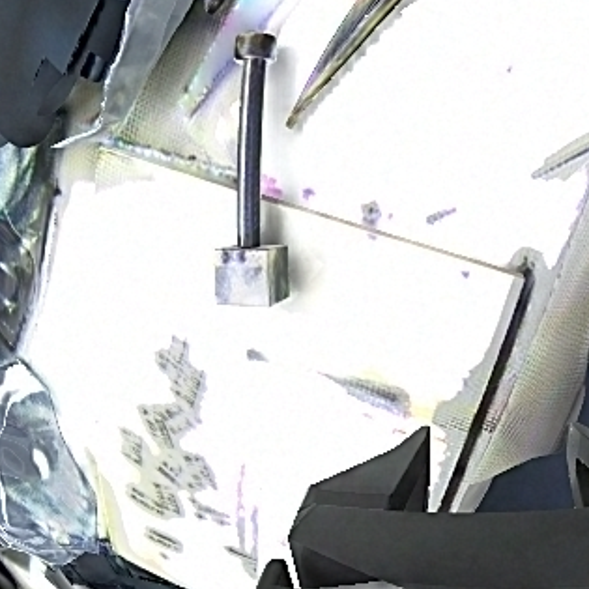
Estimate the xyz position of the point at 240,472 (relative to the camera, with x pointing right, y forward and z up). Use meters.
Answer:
(-0.038, 0.294, -0.107)

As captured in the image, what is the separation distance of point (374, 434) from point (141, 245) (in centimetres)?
15.9

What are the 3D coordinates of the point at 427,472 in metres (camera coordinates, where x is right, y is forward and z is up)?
(0.041, 0.155, -0.060)

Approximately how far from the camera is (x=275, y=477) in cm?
28.6

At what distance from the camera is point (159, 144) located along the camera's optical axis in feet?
0.84

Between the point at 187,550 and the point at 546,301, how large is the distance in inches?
12.08

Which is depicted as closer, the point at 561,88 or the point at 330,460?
the point at 561,88

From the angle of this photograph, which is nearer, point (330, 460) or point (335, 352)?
point (335, 352)

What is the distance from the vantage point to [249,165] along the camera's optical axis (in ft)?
0.71

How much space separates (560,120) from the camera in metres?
0.18

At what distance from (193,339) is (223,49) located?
0.491ft

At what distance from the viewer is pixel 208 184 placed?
0.24 m

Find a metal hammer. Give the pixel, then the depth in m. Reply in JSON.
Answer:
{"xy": [244, 272], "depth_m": 0.218}

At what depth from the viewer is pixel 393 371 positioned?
0.785ft

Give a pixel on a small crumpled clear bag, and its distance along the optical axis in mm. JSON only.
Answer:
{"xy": [58, 503], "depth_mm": 358}

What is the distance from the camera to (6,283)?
0.33m

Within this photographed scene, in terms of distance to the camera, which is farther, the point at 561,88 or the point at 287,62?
the point at 287,62

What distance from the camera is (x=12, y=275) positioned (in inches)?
12.77

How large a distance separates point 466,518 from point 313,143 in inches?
7.19
